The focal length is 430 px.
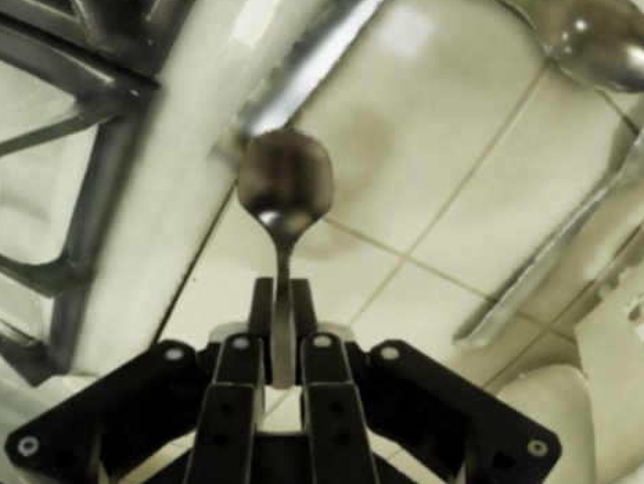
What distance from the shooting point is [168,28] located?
13.4 centimetres

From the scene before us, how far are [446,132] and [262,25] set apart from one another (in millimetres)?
80

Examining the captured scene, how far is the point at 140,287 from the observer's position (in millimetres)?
211

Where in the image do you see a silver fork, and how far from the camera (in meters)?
(283, 90), 0.141 meters

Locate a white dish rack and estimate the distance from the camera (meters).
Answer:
[614, 413], 0.163 meters

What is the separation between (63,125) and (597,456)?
0.869 feet

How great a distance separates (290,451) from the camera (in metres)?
0.086

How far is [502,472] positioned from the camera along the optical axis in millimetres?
76

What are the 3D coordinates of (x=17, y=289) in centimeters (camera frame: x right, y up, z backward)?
(-20.7, -3.5, -24.2)

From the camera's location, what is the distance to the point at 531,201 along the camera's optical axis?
179mm

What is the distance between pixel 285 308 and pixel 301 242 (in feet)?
0.123

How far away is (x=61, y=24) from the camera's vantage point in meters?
0.128

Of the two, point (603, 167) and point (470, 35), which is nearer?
point (470, 35)

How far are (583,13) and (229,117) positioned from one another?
147 millimetres

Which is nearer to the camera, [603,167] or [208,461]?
[208,461]

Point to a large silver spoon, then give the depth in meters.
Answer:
(610, 29), 0.129 meters

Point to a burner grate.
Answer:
(43, 3)

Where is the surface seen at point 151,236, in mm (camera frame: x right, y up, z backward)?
(-81, 2, -194)

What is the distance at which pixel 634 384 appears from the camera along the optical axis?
16.1 cm

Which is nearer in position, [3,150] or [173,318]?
[3,150]

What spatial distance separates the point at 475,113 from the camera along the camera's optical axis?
15.6cm
